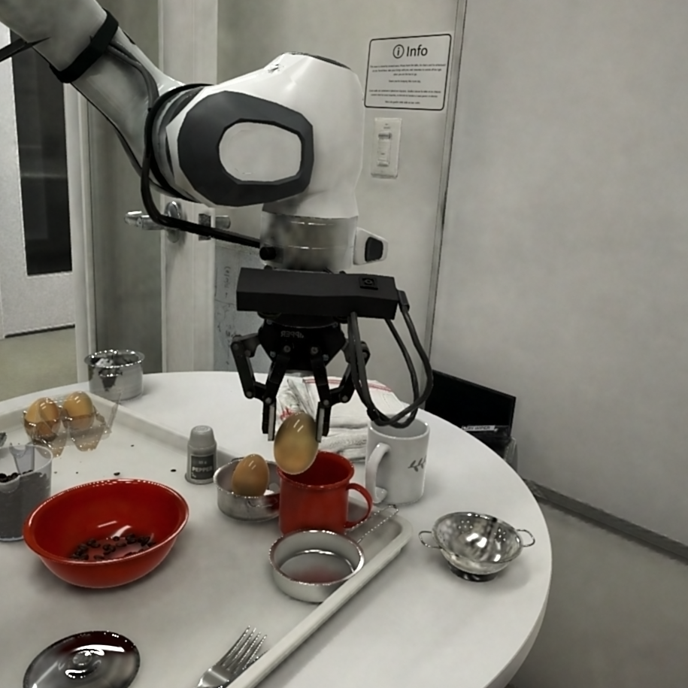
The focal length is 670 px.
The distance between the lens and the red handled fork near <212, 680> is fifty-seven centimetres.
The distance between the lens and the egg carton near <99, 407> is eighty-six centimetres.
The distance between the lens and the steel colander near <476, 547> is seventy-eight centimetres.
